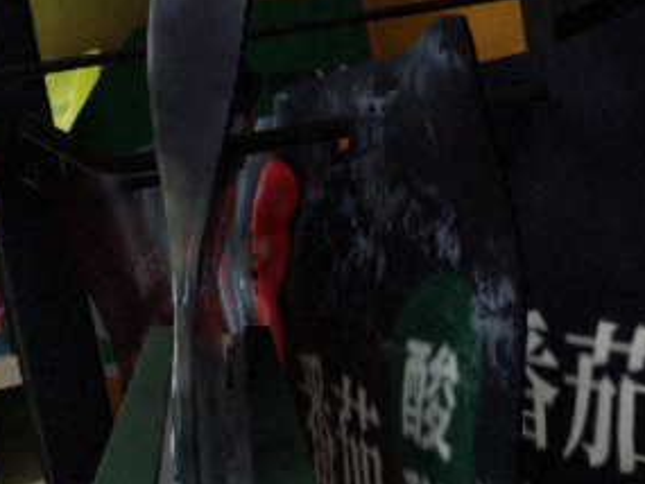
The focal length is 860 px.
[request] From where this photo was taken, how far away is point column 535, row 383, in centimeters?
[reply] About 20.1 centimeters.
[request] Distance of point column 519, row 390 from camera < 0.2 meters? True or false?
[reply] True.
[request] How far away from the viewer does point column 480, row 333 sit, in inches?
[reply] About 4.7 inches.
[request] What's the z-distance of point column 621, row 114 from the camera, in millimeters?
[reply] About 187 millimeters.
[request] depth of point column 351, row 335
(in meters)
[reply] About 0.166 meters.
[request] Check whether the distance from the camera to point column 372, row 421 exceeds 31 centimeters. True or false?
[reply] False.
